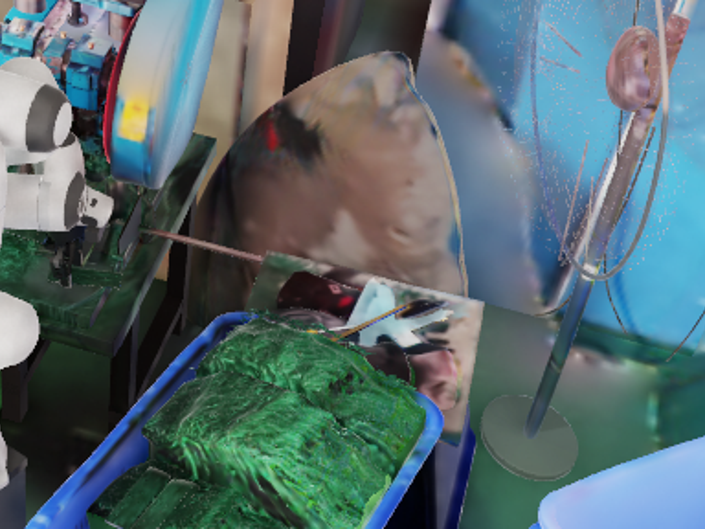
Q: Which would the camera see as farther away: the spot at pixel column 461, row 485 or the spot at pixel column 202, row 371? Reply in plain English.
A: The spot at pixel column 461, row 485 is more distant.
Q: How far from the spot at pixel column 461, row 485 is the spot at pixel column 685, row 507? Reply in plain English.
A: I'd say 115 centimeters.
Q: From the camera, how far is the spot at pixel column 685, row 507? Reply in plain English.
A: It's about 227 centimeters away.
